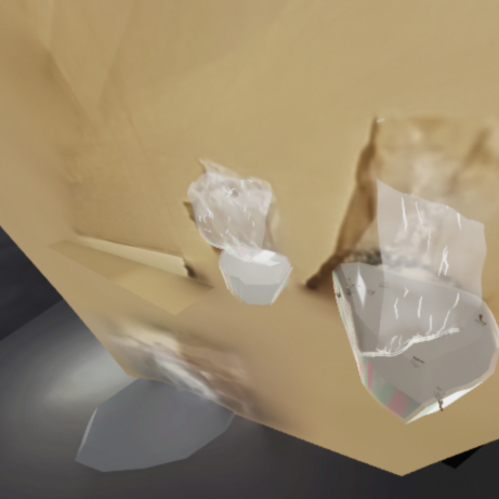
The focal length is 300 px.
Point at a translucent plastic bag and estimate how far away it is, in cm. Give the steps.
Location: (154, 424)
Edge pixels: (94, 412), (197, 450)
Apparent size = √((197 − 94)² + (450 − 412)²) = 110 px
Actual size ≈ 29.4 cm
Depth = focal length × actual size / apparent size = 300 × 29.4 / 110 = 80.2 cm
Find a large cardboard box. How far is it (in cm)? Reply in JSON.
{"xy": [166, 285], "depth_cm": 40.1}
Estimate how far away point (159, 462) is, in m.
0.751
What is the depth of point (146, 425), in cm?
76.4
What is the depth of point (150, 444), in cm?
74.7
